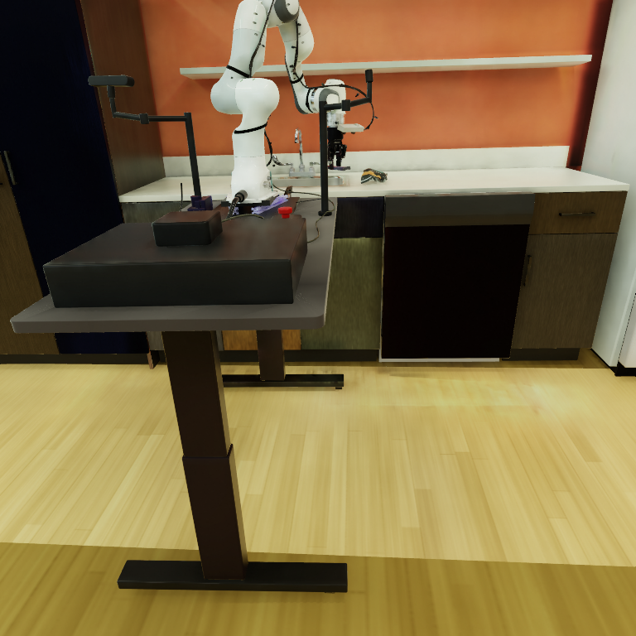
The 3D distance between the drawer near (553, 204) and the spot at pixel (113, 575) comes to 6.8 ft.
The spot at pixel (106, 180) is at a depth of 6.6 ft.
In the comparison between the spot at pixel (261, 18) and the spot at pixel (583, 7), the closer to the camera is the spot at pixel (261, 18).
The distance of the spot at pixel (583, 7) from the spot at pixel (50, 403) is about 10.1 ft.
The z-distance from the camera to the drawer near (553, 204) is 6.5 ft.
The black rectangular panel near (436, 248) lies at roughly 6.7 ft from the camera.
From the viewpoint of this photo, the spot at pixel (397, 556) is 4.5 ft away.
